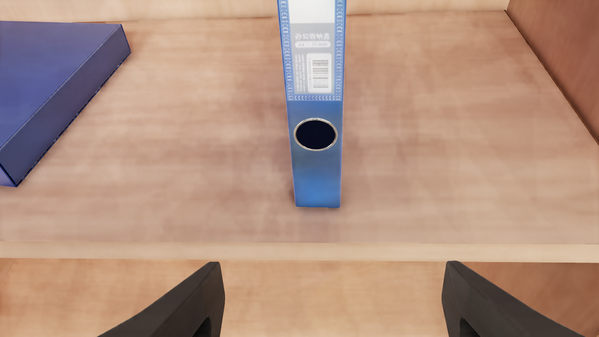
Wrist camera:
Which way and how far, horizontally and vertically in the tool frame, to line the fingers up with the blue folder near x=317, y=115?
Left: 0.2 inches, down: 0.4 inches.
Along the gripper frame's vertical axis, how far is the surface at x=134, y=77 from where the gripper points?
Down: 1.8 inches.
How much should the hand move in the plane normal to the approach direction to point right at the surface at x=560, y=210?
Right: 7.3 inches, down: 3.7 inches.
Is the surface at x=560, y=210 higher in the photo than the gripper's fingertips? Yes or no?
Yes.
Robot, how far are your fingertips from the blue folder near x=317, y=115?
Around 6.5 inches.
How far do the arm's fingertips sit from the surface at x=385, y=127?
Around 11.9 inches.
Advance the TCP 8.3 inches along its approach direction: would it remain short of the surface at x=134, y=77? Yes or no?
Yes.
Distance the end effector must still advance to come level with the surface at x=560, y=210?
Around 7.5 inches.
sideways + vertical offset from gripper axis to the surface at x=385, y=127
Right: 2.4 inches, down: 2.6 inches.
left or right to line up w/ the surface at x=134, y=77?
Left.
